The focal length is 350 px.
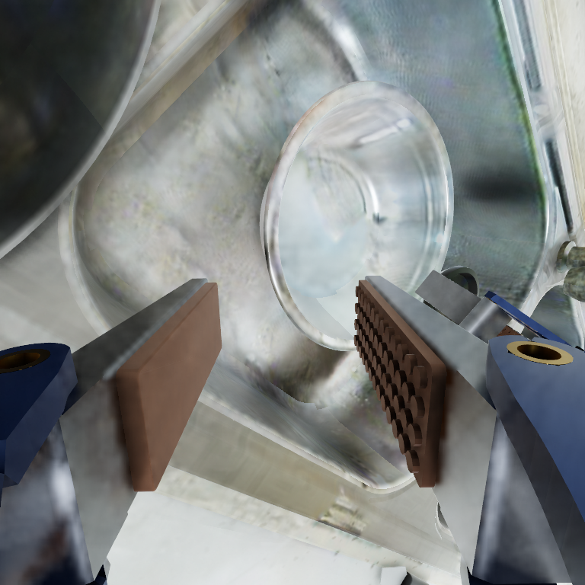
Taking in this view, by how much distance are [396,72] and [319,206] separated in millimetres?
153

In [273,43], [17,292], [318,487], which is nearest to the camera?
[17,292]

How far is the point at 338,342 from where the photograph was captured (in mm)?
332

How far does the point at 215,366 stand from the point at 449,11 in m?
0.354

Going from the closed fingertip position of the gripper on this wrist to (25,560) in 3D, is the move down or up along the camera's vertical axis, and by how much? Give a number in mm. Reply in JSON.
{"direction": "down", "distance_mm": 24}

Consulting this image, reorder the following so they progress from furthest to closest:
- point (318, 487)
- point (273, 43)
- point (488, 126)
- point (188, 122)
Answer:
point (488, 126)
point (273, 43)
point (188, 122)
point (318, 487)

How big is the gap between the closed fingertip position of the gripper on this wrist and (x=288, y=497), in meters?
0.191

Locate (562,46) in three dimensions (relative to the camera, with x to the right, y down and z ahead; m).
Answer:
(0.243, -0.221, 0.315)

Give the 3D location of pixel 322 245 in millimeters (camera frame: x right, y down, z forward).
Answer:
(35, -54, 402)

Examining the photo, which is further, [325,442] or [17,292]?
[325,442]

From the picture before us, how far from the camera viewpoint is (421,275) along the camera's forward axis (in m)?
0.403

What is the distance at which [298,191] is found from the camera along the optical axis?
1.210 ft

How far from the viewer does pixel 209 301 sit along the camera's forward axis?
0.088m

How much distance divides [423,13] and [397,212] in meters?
0.188

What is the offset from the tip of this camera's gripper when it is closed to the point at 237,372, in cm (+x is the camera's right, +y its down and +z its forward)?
(-5.3, 7.2, 24.2)

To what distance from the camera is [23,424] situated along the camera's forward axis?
0.028 meters

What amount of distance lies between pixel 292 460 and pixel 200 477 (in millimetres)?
69

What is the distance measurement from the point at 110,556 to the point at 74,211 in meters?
0.205

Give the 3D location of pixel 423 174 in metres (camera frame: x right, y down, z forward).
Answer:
(0.142, -0.128, 0.380)

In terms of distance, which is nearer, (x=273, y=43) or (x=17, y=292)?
(x=17, y=292)

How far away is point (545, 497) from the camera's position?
24 millimetres

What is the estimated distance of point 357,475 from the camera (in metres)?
0.303

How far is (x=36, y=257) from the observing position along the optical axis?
0.138 meters

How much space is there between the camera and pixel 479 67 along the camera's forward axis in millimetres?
309

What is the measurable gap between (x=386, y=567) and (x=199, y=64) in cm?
46.6

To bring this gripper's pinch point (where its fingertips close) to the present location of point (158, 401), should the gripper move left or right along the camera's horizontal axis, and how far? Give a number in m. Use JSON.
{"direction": "left", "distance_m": 0.019}

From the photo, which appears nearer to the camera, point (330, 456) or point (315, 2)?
point (330, 456)
